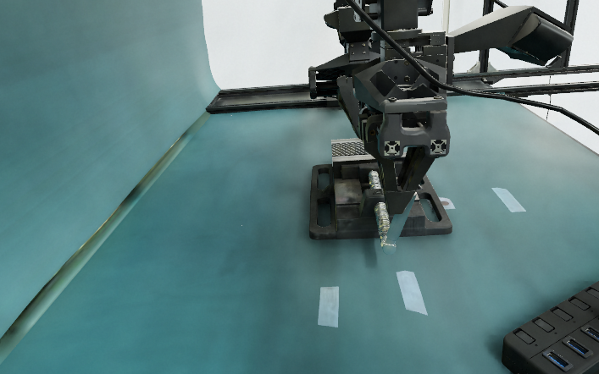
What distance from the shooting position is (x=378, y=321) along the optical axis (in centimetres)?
36.9

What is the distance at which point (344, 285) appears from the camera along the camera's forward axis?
413 mm

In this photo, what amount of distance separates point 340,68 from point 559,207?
338 mm

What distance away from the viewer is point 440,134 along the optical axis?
26.7 cm

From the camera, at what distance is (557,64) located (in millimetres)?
1048

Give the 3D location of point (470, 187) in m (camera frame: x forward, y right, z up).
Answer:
(0.564, 0.233, 0.001)

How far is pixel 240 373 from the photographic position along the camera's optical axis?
0.335 metres

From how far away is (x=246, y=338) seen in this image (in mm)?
365

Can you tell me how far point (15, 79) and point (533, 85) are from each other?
973mm

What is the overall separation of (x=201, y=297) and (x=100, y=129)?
1.034ft

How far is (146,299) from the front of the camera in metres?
0.421

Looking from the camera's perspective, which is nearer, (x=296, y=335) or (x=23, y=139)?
(x=296, y=335)

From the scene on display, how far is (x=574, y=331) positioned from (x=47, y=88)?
22.73 inches

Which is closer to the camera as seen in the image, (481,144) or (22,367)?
(22,367)

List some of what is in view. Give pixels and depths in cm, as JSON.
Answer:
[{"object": "bench vise", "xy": [346, 198], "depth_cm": 50.5}]

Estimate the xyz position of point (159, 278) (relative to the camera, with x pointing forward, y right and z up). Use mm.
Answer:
(448, -148, -96)

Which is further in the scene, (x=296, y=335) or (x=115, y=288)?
(x=115, y=288)

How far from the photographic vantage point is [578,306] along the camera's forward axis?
13.04 inches
